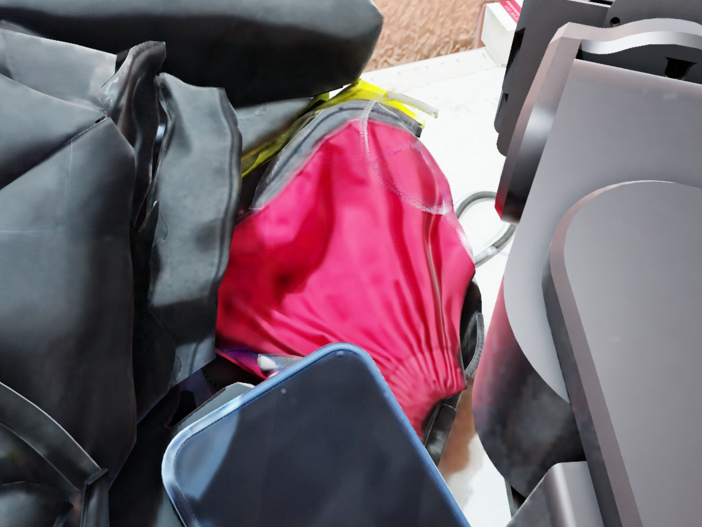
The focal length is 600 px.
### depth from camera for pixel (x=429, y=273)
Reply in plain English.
Depth: 10.1 inches.

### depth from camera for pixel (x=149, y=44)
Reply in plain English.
Depth: 8.0 inches.

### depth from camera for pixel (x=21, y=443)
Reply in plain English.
Depth: 6.5 inches.

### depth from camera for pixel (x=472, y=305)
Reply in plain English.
Depth: 11.0 inches.

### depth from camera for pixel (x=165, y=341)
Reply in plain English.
Depth: 8.0 inches.

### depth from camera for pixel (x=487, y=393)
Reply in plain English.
Depth: 5.4 inches.

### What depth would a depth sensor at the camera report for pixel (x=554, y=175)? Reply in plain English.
Maybe 5.1 inches.

